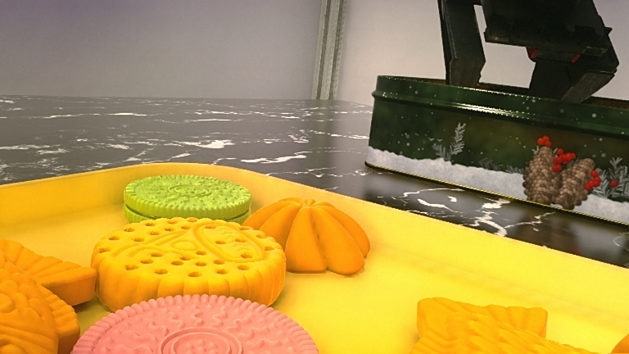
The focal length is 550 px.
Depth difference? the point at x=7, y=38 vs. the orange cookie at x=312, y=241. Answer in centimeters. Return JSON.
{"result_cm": 38.3}

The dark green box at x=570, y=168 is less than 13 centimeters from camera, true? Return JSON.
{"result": false}

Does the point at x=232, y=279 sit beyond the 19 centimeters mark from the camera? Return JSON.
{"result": false}

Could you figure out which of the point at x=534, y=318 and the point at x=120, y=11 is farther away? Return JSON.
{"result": "point at x=120, y=11"}

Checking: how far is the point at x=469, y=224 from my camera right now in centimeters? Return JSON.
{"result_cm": 24.5}

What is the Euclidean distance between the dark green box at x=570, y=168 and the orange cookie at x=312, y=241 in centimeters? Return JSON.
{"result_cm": 17.3}

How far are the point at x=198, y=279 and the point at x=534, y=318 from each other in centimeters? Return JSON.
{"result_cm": 7.4}

